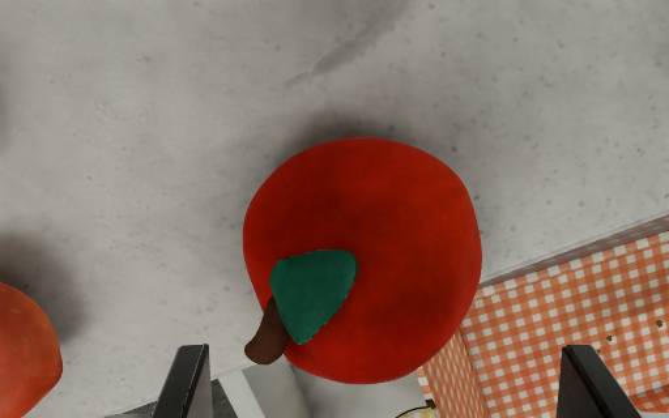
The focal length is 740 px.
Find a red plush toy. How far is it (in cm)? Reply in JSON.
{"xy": [362, 234], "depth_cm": 20.8}
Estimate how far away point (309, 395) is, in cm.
48.5
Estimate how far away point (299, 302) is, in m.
0.217
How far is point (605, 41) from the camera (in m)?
0.262
